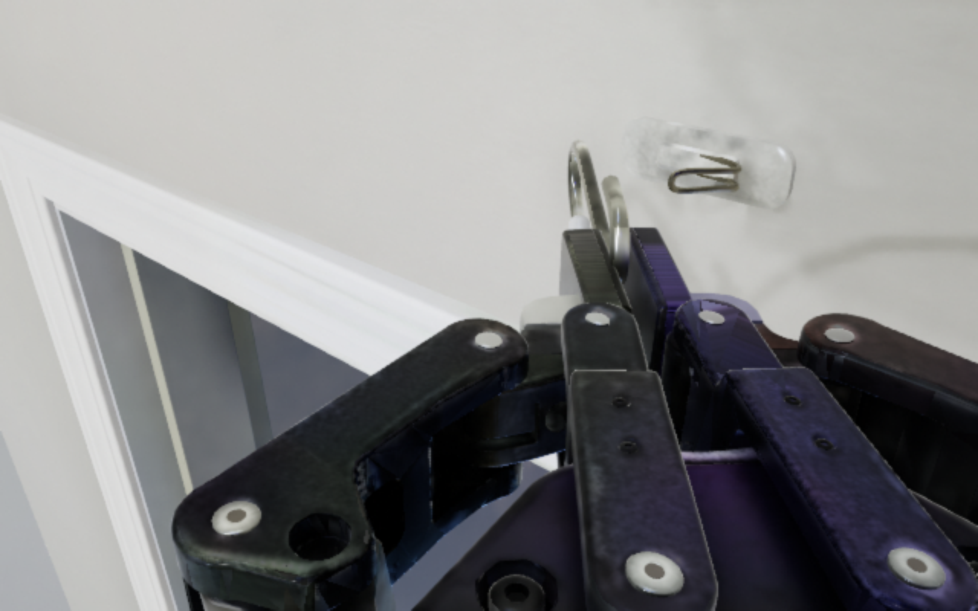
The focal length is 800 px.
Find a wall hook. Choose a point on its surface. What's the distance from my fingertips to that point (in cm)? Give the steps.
Where the fingertips would meet: at (602, 276), depth: about 17.3 cm
Wall hook: at (689, 162), depth: about 22.2 cm
Ahead = object depth - fingertip depth = 22.2 - 17.3 = 4.9 cm
Right of the fingertips: about 3.1 cm
Down from the fingertips: about -3.4 cm
Straight-line distance = sqrt(ahead^2 + right^2 + down^2) = sqrt(4.9^2 + 3.1^2 + (-3.4)^2) = 6.7 cm
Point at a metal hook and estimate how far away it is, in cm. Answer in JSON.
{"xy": [615, 206], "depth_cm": 14.9}
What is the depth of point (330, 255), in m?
0.360
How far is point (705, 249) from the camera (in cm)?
23.6
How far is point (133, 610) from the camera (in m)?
0.923
